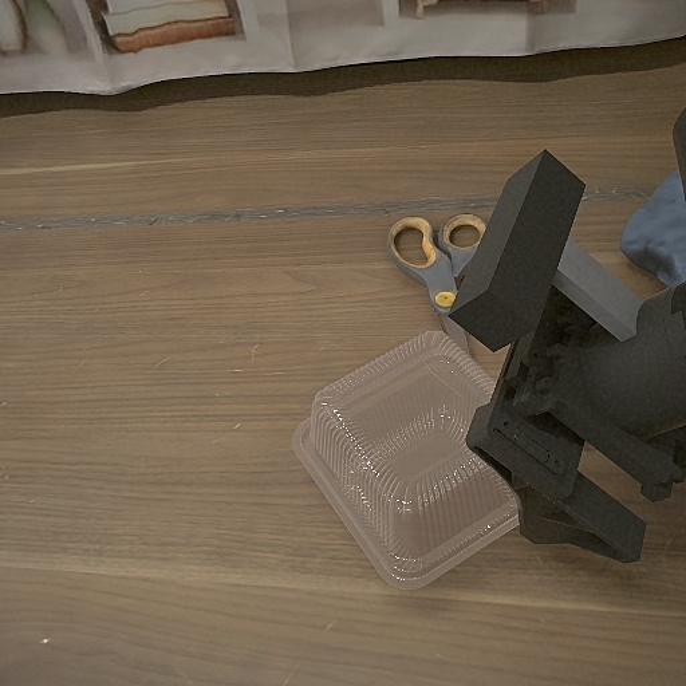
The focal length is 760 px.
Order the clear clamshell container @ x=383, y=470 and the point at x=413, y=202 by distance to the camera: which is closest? the clear clamshell container @ x=383, y=470
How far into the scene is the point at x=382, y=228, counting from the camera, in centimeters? 67 cm
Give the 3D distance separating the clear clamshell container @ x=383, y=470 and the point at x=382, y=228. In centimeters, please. 32 cm
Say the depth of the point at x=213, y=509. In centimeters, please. 50 cm
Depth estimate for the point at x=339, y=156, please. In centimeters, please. 75 cm
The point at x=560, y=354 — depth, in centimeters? 34 cm
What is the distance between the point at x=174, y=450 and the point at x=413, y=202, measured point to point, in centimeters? 31 cm
